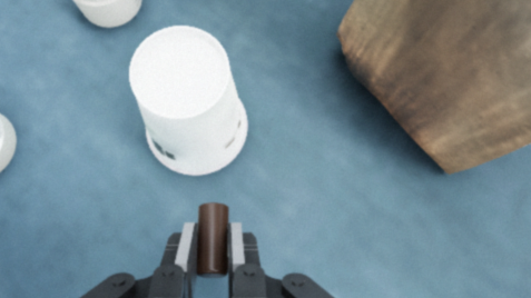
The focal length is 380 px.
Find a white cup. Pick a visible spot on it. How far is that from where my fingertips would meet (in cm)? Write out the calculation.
Where the fingertips would meet: pixel (212, 246), depth ≈ 19.0 cm
White cup: pixel (175, 66), depth ≈ 20.1 cm
Ahead = object depth - fingertip depth = 20.1 - 19.0 = 1.1 cm
Right of the fingertips ≈ -2.0 cm
Down from the fingertips ≈ -9.2 cm
Distance = √(ahead² + right² + down²) = √(1.1² + (-2.0)² + (-9.2)²) = 9.5 cm
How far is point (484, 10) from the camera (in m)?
0.16
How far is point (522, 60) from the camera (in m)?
0.16
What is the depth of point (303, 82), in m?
0.28
